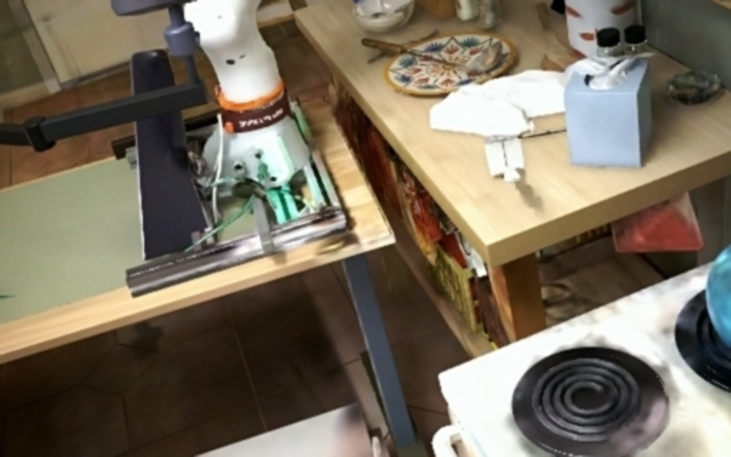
Input: From the camera's point of view, is the blue tissue box at pixel 616,117 more than 2 m away?
Output: No
Input: Okay, the surface at 596,154 versus the yellow-green box at pixel 459,294: which one's closer to the camera?
Output: surface at 596,154
Input: How far from the camera would you say the surface at 251,196 is? Measure in m. Leave out the unit.
Output: 1.63
Input: depth check: the surface at 89,126 vs the surface at 220,40, which is farther
Output: surface at 220,40
Input: Please report the distance between the lens and the surface at 593,53. Measure in m. Leave out the unit.
Output: 1.74
Input: Please report the distance between the lens and the surface at 264,127. Measure in m. Leave out the unit.
Output: 1.66
Input: How much distance lies between the blue tissue box at pixel 616,117 and the surface at 220,40, point to point? Measure in m. Leave out the unit.
Output: 0.65
Input: what is distance of the surface at 436,104 to the camera
Measure in m. Leave out the unit.
Output: 1.72
